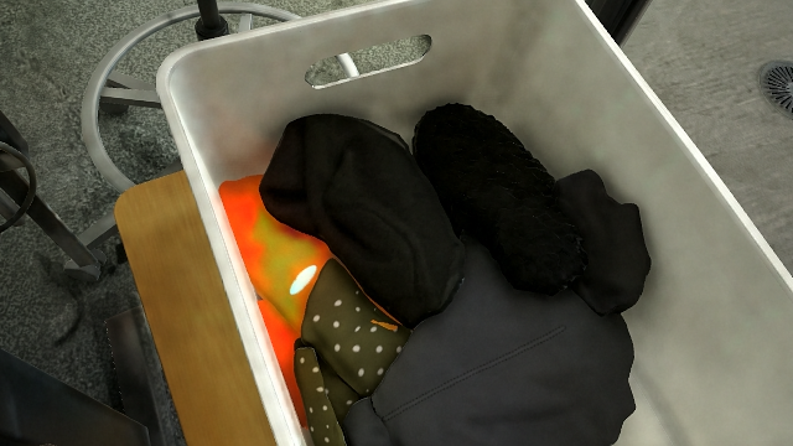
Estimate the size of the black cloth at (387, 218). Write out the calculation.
Real span ≈ 17.3 cm
Edge pixels: (283, 132), (463, 282)
Apparent span = √((463 - 283)² + (282 - 132)²) = 234 px
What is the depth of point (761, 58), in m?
1.654
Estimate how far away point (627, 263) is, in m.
0.405
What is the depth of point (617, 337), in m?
0.418
